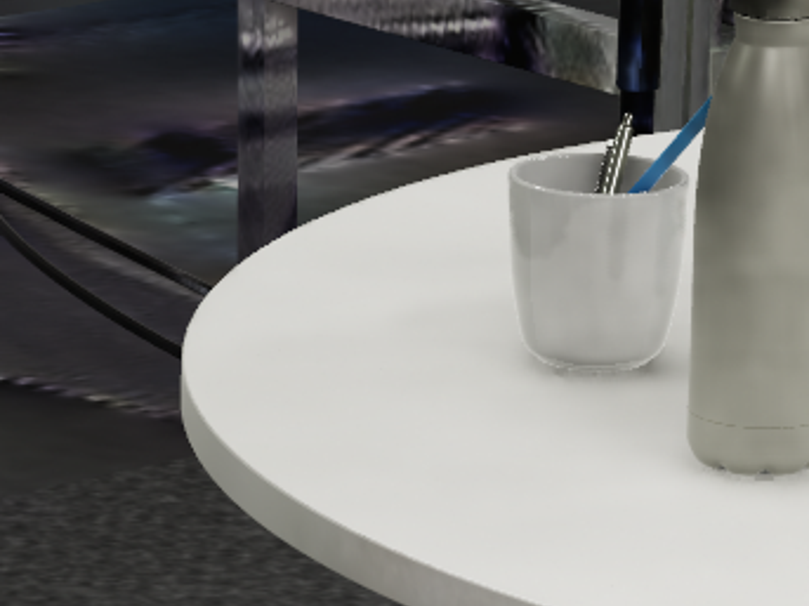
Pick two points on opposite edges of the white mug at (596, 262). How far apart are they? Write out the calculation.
True size ≈ 8.8 cm
Edge pixels: (509, 257), (681, 267)
Size in pixels = √((681 - 509)² + (267 - 257)²) = 172 px
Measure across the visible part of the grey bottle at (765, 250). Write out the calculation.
True size ≈ 22.1 cm
Edge pixels: (757, 473), (774, 19)
Size in pixels = √((774 - 757)² + (473 - 19)²) = 454 px
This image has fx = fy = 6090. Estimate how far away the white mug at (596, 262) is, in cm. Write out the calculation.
Depth = focal length · true size / size in pixels = 6090 · 8.8 / 172 = 311.6 cm
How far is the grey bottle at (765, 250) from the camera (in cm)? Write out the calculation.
Depth = focal length · true size / size in pixels = 6090 · 22.1 / 454 = 296.5 cm
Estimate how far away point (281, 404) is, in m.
3.034
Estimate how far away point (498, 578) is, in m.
2.770
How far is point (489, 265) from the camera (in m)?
3.315
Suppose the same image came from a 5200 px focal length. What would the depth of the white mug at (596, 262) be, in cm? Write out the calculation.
Depth = focal length · true size / size in pixels = 5200 · 8.8 / 172 = 266.0 cm
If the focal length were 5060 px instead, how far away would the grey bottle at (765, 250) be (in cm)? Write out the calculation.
Depth = focal length · true size / size in pixels = 5060 · 22.1 / 454 = 246.3 cm
